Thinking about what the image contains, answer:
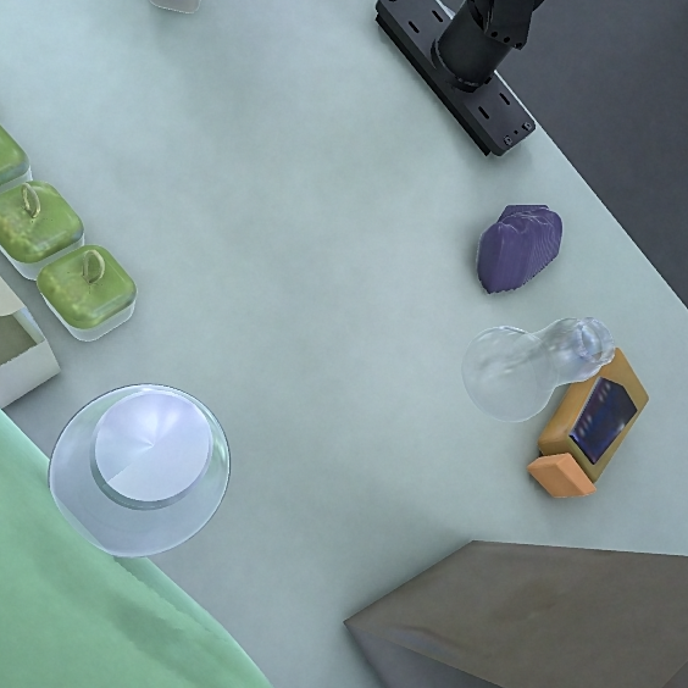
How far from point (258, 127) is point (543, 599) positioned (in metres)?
0.40

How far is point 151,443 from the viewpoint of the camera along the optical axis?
0.14 meters

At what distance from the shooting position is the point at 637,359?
528mm

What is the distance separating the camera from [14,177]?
0.32 meters

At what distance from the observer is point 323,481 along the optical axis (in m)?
0.37

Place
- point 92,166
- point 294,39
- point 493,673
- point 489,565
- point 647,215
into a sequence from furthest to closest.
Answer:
point 647,215 → point 294,39 → point 92,166 → point 489,565 → point 493,673

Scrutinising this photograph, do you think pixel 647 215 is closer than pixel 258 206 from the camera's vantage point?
No

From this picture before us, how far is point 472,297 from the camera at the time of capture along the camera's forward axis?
1.543ft

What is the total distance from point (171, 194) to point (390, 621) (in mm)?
333

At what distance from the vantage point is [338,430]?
1.256ft

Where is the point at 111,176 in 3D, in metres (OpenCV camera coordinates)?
(-0.169, -0.122, 0.377)

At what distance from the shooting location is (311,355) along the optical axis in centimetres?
39.3

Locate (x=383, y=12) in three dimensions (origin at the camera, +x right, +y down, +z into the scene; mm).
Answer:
(40, -329, 517)

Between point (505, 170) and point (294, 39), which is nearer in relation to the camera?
point (294, 39)

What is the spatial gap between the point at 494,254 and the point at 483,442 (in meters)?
0.17

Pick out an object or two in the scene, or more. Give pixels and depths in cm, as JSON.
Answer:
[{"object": "green case", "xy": [37, 211], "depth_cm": 29.7}, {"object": "clear glass container", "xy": [522, 365], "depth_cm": 39.1}]

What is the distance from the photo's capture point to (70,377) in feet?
1.07

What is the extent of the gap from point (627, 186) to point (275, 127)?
6.030ft
